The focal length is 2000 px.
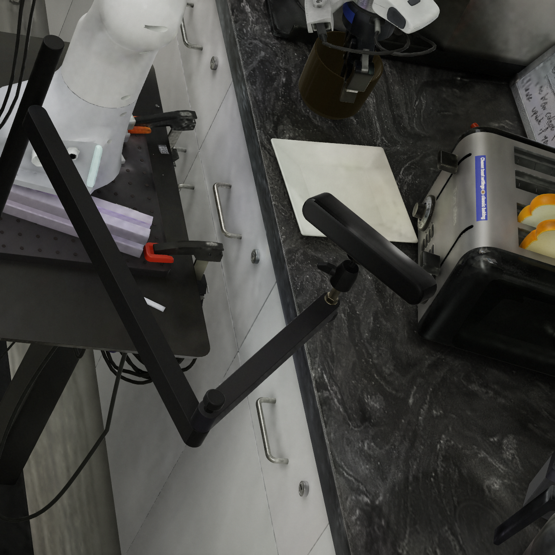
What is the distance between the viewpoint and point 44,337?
103.14 inches

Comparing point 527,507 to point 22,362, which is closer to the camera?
point 527,507

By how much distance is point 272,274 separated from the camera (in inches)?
109.42

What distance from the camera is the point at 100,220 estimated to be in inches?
88.31

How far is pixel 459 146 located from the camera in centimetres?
275.9

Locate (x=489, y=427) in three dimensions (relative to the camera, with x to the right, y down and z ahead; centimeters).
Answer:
(28.0, 19.8, 264.7)

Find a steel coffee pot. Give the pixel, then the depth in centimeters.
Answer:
(547,502), 237.6 centimeters

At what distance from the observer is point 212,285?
2.998 metres

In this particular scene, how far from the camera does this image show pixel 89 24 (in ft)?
8.370

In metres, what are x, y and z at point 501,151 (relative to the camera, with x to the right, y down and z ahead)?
(0.305, -0.172, 2.731)

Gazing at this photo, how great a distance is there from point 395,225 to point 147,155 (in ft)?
1.250

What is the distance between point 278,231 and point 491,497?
477 mm

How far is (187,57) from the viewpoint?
3217mm

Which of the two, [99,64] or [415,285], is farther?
[99,64]

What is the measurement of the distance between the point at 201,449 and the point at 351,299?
0.398 metres

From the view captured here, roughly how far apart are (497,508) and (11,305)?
685 mm

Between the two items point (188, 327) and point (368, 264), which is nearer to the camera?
point (368, 264)

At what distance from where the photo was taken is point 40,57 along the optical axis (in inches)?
89.95
